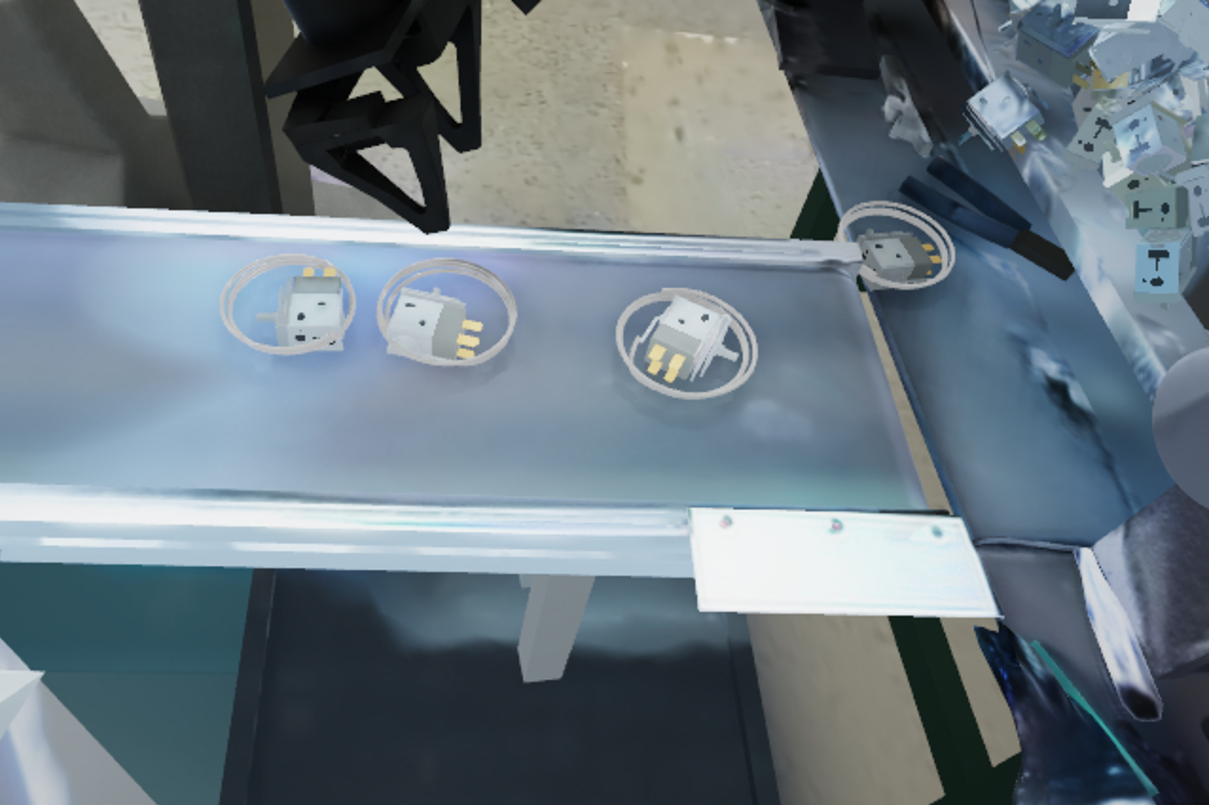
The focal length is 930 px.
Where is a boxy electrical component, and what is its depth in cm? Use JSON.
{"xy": [681, 345], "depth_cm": 55.5}
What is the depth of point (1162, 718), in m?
0.503
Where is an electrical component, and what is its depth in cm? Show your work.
Pixel: (425, 321)
Edge pixels: (377, 311), (515, 311)
Apparent span = 515 - 377 = 138 px
Real span ≈ 8.4 cm
Depth = focal length · real span / apparent span = 930 · 8.4 / 138 = 56.6 cm
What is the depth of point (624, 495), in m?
0.518
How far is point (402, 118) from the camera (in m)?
0.399
